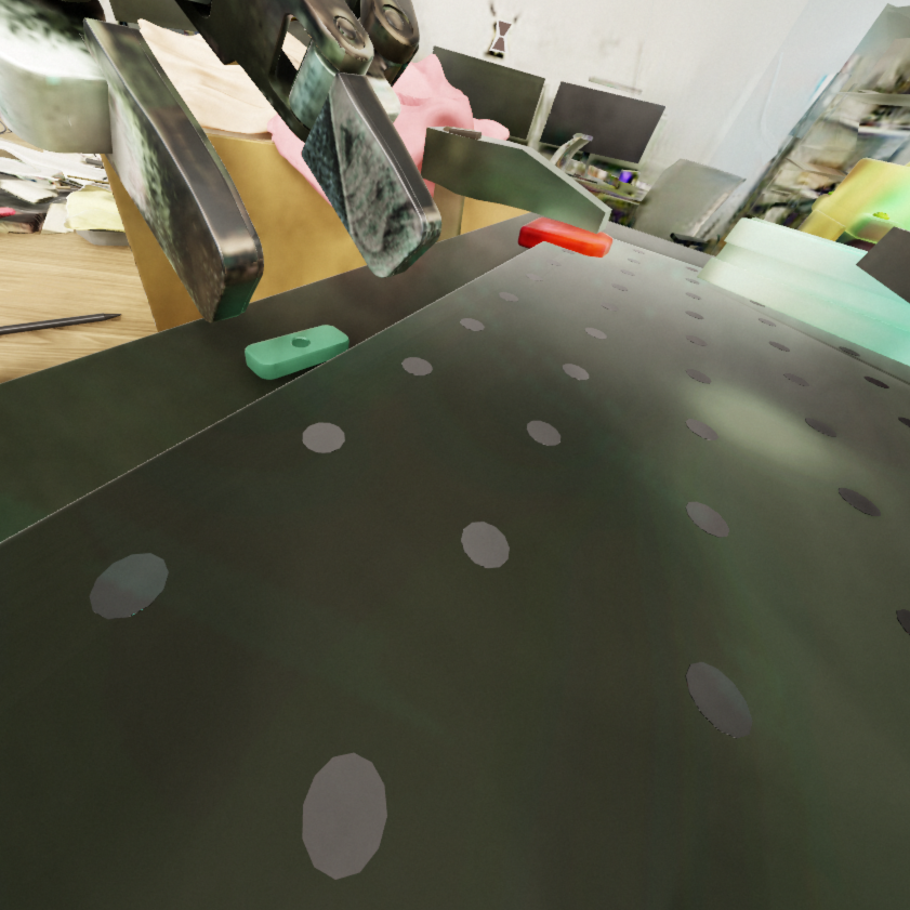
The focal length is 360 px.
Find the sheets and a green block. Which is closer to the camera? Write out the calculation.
Sheets: at (26, 169), depth ≈ 71.8 cm
Green block: at (300, 356), depth ≈ 7.8 cm
Depths: 7.8 < 71.8
Closer: green block
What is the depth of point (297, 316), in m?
0.098
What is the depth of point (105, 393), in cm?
6.6
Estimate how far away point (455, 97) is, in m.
0.341
